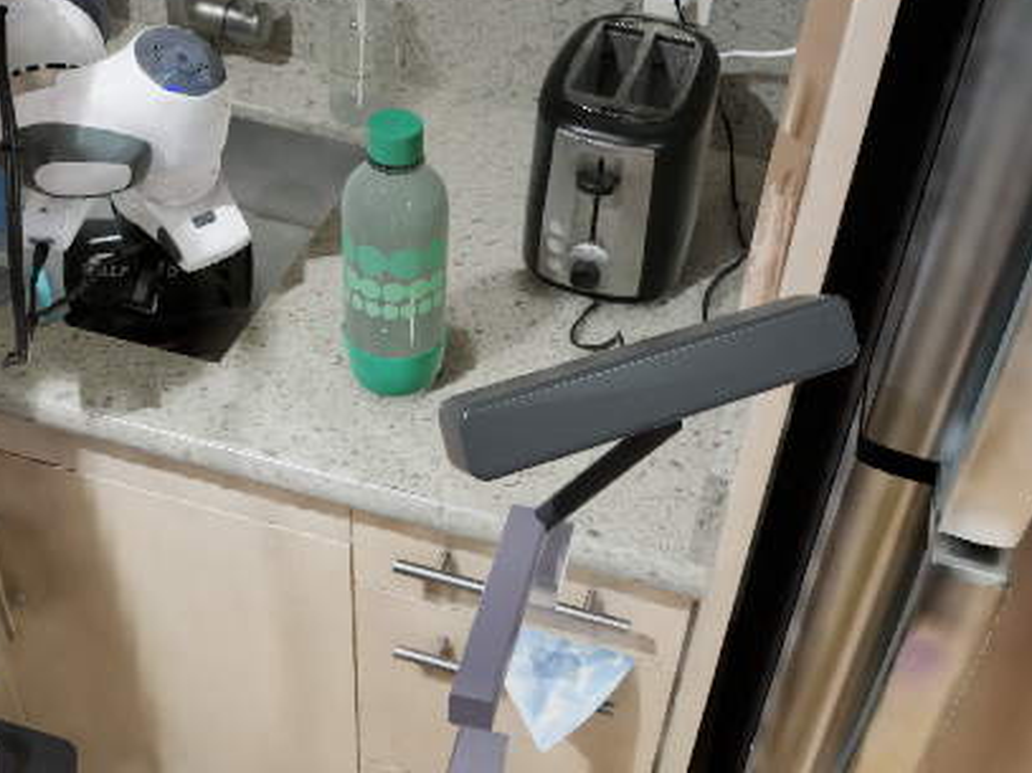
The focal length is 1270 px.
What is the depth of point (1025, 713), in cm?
74.7
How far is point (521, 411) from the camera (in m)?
0.47
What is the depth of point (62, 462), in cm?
113.8
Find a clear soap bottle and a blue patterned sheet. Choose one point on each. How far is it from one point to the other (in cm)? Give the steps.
Clear soap bottle: pixel (366, 46), depth ≈ 134.2 cm
Blue patterned sheet: pixel (566, 690), depth ≈ 109.5 cm
Offset across the image ≈ 64.6 cm
Depth offset = 134.2 - 109.5 = 24.7 cm
Total distance = sqrt(offset across the image^2 + depth offset^2) = sqrt(64.6^2 + 24.7^2) = 69.2 cm
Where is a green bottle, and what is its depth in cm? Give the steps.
Pixel: (394, 285)
Opposite edges: (342, 276), (445, 276)
Size in pixels = 445 - 342 = 103 px
Physical size ≈ 8.2 cm
Depth = focal length * physical size / size in pixels = 1270 * 8.2 / 103 = 101.1 cm
